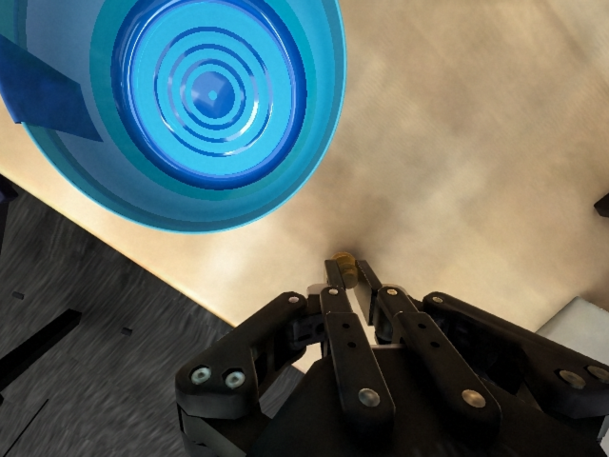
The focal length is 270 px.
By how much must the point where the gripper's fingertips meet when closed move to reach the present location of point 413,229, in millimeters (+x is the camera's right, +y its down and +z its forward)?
(45, -27, 5)

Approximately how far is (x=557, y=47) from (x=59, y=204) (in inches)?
11.58

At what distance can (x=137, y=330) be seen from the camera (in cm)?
129.0

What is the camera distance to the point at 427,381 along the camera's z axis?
0.244ft

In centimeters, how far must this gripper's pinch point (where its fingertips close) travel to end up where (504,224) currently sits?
10.9

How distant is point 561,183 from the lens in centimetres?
16.6

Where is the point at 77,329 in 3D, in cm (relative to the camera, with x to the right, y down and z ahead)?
(-109.4, 48.8, 126.9)

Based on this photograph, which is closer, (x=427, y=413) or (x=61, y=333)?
(x=427, y=413)

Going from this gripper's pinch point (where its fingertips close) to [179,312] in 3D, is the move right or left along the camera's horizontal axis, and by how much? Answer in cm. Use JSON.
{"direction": "left", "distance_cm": 62.8}

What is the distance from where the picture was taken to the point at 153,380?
1.383 m

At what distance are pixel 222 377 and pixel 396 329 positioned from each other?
0.063 m

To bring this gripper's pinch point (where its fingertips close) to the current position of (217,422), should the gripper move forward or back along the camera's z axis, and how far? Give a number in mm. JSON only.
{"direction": "back", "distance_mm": 96}

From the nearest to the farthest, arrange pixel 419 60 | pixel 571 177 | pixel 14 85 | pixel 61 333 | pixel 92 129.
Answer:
pixel 14 85 < pixel 92 129 < pixel 419 60 < pixel 571 177 < pixel 61 333

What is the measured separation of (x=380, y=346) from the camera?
9.1 cm

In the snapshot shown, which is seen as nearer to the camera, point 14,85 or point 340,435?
point 340,435

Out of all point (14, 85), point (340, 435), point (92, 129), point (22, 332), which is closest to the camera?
point (340, 435)

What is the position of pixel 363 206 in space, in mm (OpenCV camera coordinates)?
(36, -14, 165)

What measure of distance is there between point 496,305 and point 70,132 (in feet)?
0.864

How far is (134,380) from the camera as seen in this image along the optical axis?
1376 mm

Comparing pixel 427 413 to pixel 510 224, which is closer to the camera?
pixel 427 413

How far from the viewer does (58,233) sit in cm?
112.8

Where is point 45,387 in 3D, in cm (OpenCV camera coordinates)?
(-133.5, 81.5, 135.5)

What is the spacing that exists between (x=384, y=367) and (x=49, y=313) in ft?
5.641

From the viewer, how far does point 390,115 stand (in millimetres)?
150

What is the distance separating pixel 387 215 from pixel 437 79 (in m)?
0.079

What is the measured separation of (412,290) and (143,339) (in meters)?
1.509

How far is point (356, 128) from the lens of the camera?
15.1 cm
